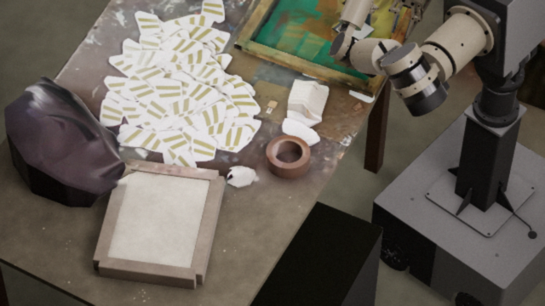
Estimate depth: point column 323, row 73. I need it in cm. Just the number.
=> 455
does the framed panel at column 140, row 221 sit further than 200 cm away from the lens
=> yes
Length of the straight line joining the brown packing tape roll at column 302, row 167 and the framed panel at column 140, row 221? I need it in cm. Just the number.
=> 47
Determine whether point column 131, row 120 is positioned at a distance of less than 300 cm from the camera.
=> no
Let me know the depth of point column 44, row 161. I need it in cm. Just the number.
=> 422
Tell me the distance from the viewpoint to the brown packing tape roll at column 302, row 167. I need it in cm. Just the number.
=> 432
Need depth of point column 305, row 152 from the camera. I need it in cm. Just the number.
=> 434
